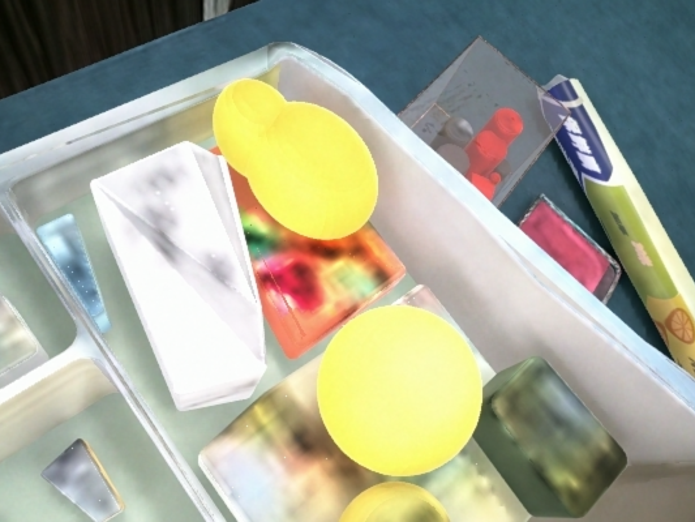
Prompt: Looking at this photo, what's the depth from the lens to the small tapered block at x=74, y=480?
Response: 11.4 cm.

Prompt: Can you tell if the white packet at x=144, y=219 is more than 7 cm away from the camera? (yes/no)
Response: Yes.

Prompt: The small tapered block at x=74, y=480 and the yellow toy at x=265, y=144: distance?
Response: 8.0 cm.

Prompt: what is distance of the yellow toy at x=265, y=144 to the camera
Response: 11.9 cm.

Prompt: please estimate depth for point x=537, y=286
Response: 12.0 cm.

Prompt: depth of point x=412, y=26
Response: 45.9 cm.

